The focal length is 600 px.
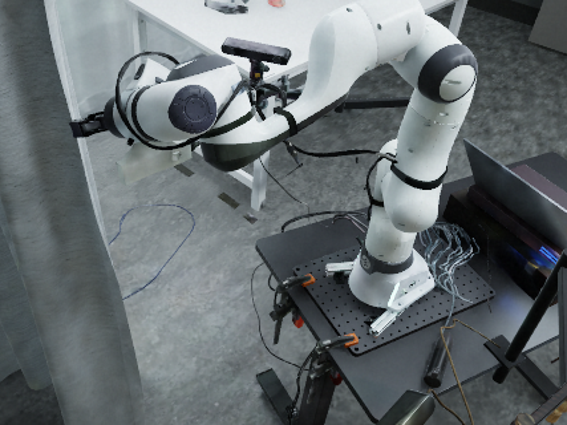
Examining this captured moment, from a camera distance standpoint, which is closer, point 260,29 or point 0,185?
point 0,185

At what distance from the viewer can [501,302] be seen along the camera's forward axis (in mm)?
1576

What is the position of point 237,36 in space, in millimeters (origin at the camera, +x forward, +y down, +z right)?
(2720, -805, -213)

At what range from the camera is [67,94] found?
1.091m

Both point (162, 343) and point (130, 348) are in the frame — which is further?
point (162, 343)

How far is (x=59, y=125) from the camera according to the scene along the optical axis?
1201 mm

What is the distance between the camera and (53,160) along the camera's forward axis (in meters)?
1.241

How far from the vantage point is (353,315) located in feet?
4.852

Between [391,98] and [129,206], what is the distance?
167.7cm

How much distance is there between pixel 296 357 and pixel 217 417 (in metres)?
0.399

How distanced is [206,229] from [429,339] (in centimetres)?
158.1

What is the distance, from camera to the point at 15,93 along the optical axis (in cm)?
110.5

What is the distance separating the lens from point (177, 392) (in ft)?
7.132

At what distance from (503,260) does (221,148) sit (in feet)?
3.404

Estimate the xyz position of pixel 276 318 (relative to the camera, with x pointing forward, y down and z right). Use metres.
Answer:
(1.567, 0.278, -0.018)

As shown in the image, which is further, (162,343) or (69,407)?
(162,343)

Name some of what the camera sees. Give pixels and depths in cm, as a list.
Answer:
- laptop (534, 218): 154.9 cm
- dark grey cylinder (440, 357): 137.5 cm

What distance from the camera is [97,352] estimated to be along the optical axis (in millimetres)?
1651
